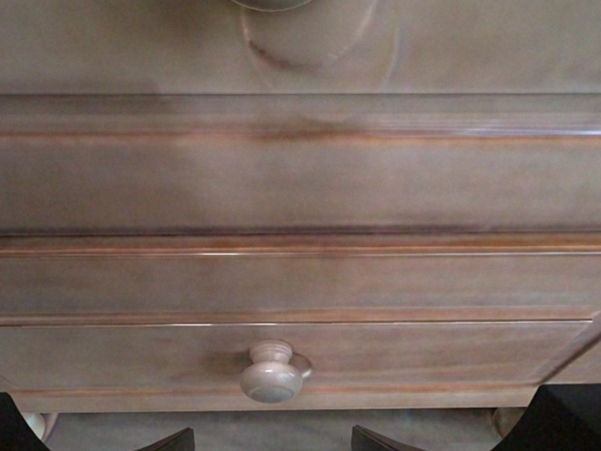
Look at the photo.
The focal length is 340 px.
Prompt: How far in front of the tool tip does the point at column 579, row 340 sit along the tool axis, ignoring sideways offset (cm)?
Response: ~2.9 cm

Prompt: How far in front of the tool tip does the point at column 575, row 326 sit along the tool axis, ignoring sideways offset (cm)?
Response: ~2.1 cm

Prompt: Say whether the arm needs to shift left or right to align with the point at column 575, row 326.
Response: right

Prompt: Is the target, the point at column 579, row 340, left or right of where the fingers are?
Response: right

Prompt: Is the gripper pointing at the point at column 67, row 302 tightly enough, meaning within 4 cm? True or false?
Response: false

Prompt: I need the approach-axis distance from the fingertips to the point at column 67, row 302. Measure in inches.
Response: ~0.5 in

